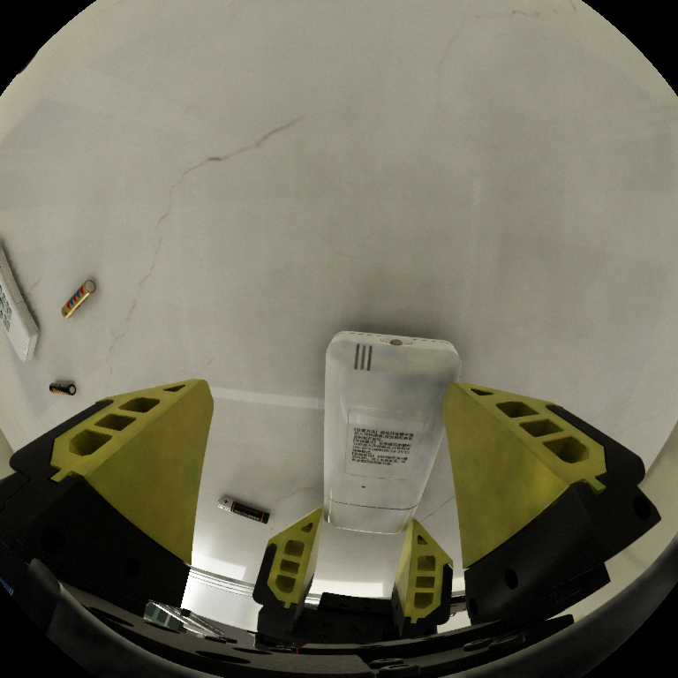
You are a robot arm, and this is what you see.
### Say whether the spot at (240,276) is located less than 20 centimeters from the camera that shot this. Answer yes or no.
yes

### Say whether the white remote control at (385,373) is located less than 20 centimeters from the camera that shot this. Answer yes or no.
yes

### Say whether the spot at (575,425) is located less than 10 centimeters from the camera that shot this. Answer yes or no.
yes

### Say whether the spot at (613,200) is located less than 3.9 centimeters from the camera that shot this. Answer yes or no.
no

